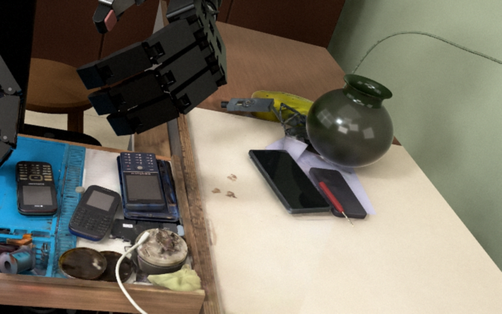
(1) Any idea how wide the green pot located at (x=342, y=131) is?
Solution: 0.156 m
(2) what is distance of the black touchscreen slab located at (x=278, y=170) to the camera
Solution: 0.897 m
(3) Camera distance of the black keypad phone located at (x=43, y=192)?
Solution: 0.676 m
